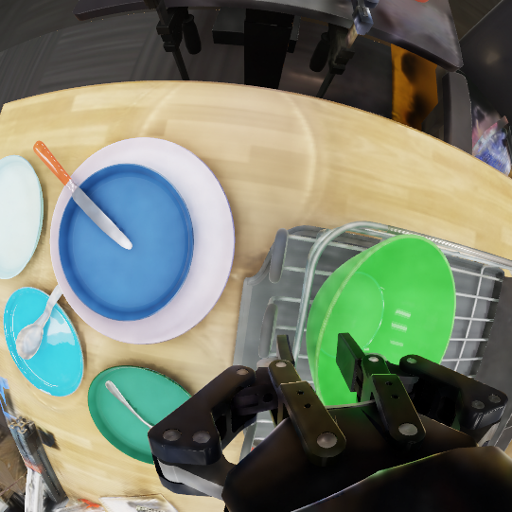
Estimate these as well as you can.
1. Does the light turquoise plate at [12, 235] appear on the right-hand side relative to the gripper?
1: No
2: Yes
1
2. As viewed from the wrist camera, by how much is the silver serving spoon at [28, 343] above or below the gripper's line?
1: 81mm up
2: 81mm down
2
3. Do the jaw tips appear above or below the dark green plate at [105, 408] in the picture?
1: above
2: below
1
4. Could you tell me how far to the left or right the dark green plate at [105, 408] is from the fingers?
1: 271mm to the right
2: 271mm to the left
2
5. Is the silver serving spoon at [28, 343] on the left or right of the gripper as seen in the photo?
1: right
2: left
2
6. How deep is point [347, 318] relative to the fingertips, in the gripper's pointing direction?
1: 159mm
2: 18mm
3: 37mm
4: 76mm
4
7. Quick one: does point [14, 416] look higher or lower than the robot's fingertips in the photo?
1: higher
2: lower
2
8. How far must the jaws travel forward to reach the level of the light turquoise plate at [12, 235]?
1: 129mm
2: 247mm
1
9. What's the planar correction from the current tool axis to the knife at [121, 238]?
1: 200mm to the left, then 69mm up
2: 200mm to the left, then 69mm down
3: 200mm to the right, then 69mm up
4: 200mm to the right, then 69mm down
1
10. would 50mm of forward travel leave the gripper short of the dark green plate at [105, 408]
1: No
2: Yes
2
